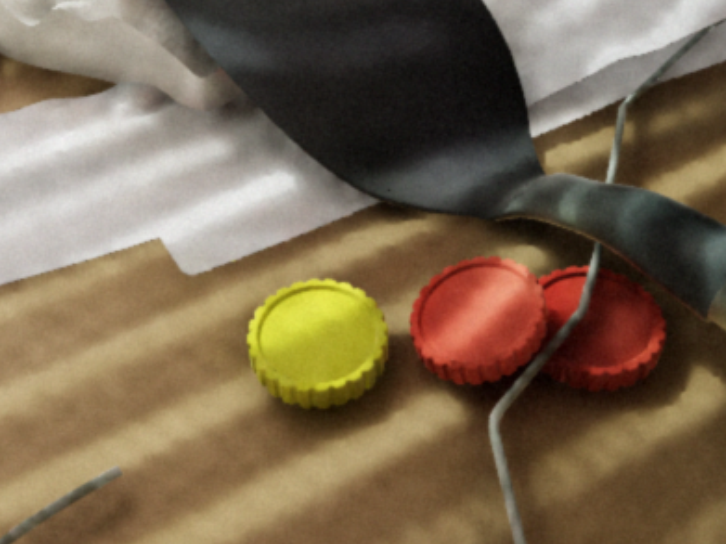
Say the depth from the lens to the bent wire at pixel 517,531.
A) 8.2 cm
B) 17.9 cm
B) 17.9 cm
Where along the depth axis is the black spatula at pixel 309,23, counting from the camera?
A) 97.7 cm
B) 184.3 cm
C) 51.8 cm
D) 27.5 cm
D) 27.5 cm
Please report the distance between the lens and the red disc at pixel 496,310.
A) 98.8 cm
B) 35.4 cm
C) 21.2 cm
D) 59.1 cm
C) 21.2 cm
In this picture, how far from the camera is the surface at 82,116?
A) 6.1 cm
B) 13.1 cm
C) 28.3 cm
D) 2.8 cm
C) 28.3 cm
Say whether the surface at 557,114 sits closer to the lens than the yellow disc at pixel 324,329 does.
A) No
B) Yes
A) No
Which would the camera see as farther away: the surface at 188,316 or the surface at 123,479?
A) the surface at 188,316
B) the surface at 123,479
A) the surface at 188,316
